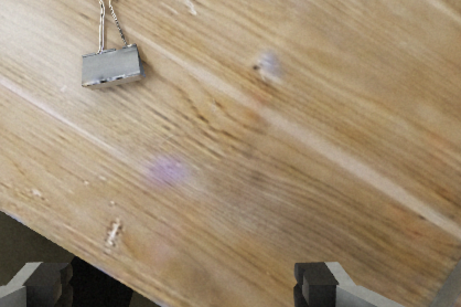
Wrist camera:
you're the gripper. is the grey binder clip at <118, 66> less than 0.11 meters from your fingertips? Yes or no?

No

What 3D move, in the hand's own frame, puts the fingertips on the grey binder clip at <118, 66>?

0.065 meters left, 0.080 meters up, 0.209 meters forward

